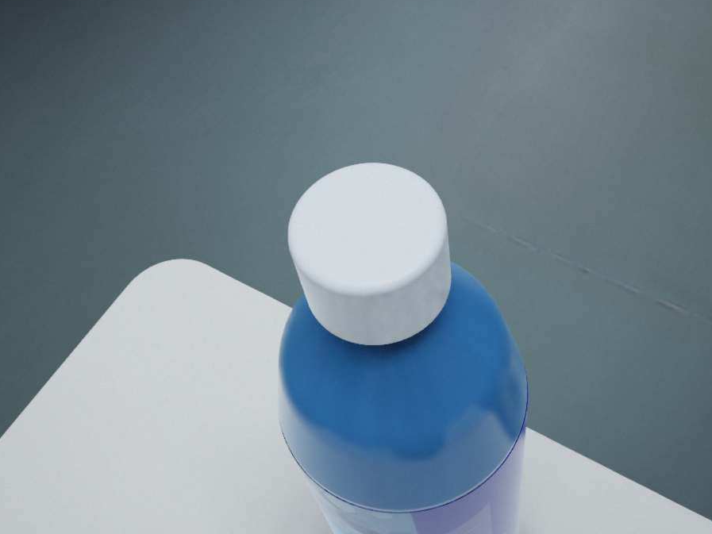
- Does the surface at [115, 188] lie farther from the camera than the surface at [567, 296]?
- yes
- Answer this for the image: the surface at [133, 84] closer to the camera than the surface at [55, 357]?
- no
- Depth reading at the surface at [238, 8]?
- 1.71 meters
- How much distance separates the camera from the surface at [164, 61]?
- 1.66 meters
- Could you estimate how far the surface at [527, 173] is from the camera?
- 1.42 meters
